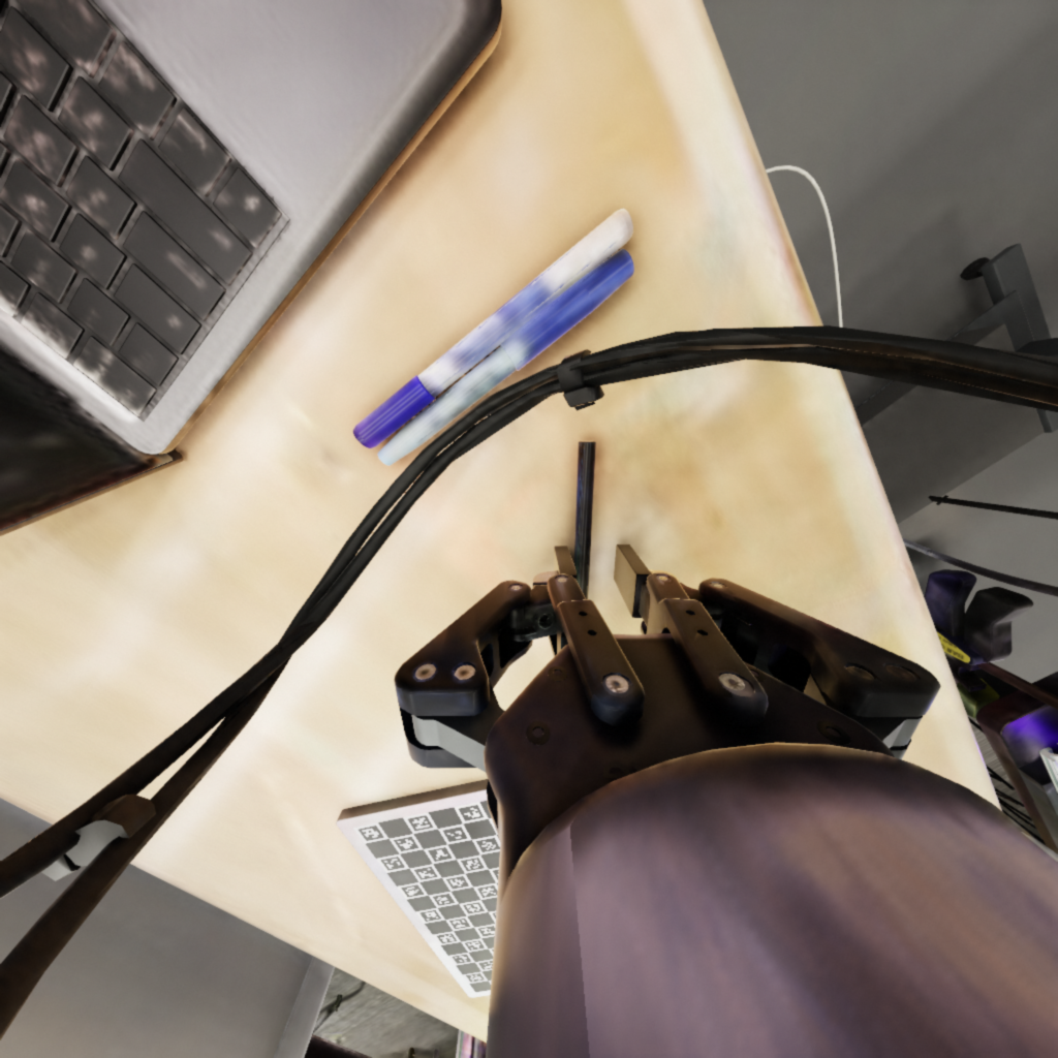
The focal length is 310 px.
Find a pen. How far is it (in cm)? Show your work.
Location: (439, 413)
Opposite edges: (380, 460), (509, 357)
Size in the image = sqrt((509 - 380)^2 + (460 - 357)^2) = 165 px
Real size: about 7.4 cm
Distance = focal length * real size / size in the image = 310 * 7.4 / 165 = 13.9 cm
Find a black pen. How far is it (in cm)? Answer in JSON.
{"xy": [581, 562], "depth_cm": 16.1}
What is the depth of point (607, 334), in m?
0.14
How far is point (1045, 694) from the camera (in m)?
0.28
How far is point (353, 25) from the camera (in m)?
0.10
